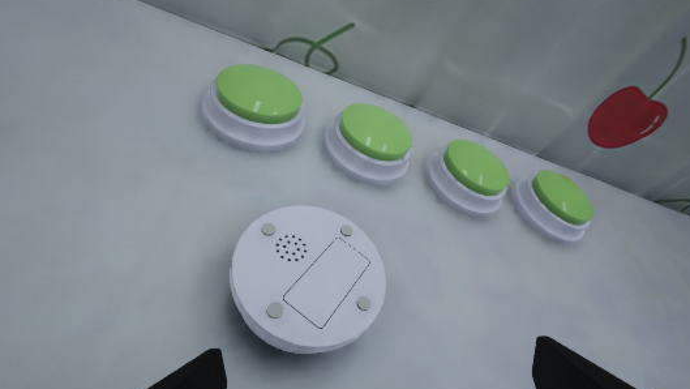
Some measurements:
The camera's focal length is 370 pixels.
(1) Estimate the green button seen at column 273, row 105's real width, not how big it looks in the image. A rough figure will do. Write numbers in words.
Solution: eight centimetres
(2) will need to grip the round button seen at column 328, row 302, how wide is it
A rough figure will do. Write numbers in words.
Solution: nine centimetres
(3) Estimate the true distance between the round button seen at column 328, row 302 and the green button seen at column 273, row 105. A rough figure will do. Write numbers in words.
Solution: seventeen centimetres
